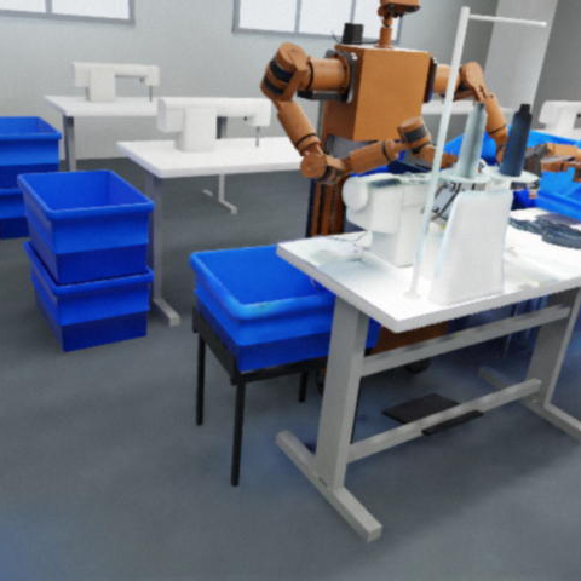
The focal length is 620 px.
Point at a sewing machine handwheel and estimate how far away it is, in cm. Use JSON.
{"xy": [358, 196], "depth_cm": 157.9}
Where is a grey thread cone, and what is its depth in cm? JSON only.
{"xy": [471, 149], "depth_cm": 133.1}
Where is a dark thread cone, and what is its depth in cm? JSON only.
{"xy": [516, 164], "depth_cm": 139.9}
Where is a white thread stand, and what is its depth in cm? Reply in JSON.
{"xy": [458, 47], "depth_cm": 126.4}
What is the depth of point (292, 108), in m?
1.90
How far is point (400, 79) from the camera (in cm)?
208.4
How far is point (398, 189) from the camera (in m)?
1.59
